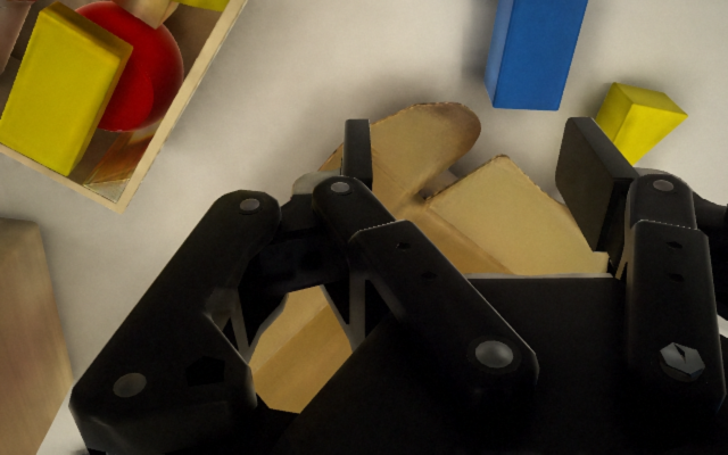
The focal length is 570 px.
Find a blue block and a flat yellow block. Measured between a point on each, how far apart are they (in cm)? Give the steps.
Blue block: pixel (546, 41), depth ≈ 23.2 cm
Flat yellow block: pixel (49, 105), depth ≈ 21.3 cm
Offset in the image plane ≈ 19.4 cm
Depth offset = 23.2 - 21.3 = 1.9 cm
Total distance = √(offset in the image plane² + depth offset²) = √(19.4² + 1.9²) = 19.5 cm
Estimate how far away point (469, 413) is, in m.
0.076
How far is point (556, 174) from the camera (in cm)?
17.0
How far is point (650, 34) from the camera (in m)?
0.259
